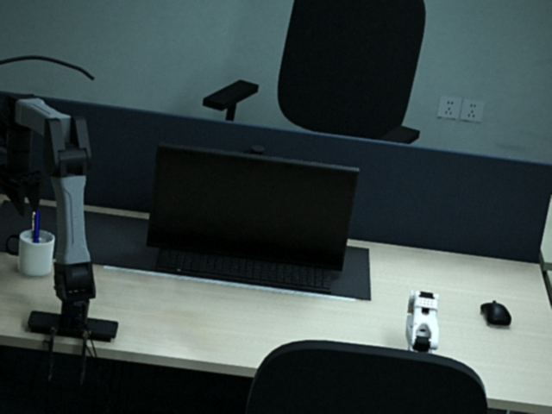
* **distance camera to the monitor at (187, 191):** 14.7 feet
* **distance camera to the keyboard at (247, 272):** 14.8 feet
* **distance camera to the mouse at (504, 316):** 14.6 feet
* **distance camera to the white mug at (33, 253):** 14.2 feet
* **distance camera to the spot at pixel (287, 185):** 14.7 feet
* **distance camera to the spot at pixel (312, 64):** 19.9 feet
